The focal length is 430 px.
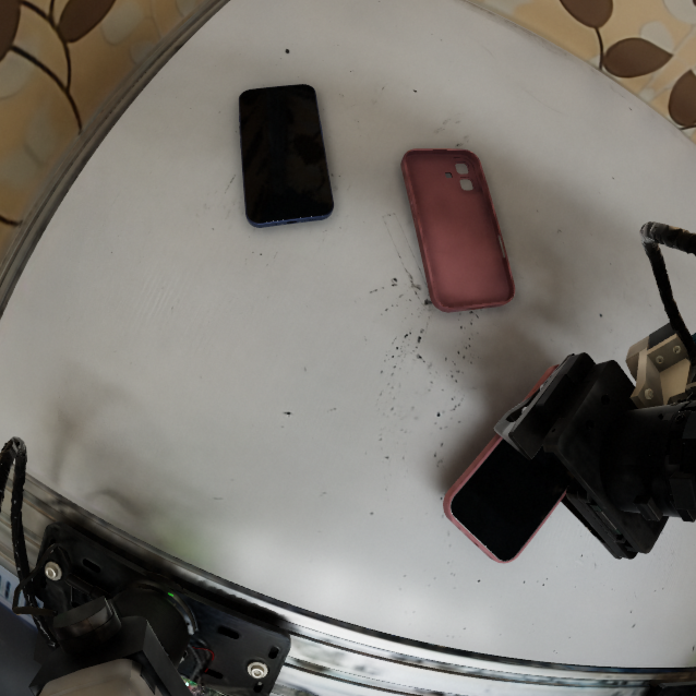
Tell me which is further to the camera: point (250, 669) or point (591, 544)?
point (591, 544)

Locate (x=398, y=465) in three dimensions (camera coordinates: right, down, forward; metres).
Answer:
(0.038, 0.088, 0.315)

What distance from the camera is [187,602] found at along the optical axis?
253 mm

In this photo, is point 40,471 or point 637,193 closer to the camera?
point 40,471

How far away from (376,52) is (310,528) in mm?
457

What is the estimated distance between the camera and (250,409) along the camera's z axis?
31.0 cm

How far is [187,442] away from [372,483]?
0.462 ft

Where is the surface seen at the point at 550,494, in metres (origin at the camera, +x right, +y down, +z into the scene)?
(0.148, 0.108, 0.282)

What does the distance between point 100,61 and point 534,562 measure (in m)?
0.650

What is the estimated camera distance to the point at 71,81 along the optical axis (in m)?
0.322

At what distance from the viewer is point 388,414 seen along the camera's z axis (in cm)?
32.1

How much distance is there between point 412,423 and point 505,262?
0.159m

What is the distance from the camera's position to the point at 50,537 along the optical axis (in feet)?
0.809

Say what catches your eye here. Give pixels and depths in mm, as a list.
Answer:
- black phone [298,180]: 338 mm

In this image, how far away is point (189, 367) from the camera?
0.310 m

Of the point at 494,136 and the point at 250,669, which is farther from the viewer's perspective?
the point at 494,136

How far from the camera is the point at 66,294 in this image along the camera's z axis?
0.307m

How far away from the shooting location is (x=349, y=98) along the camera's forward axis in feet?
1.214
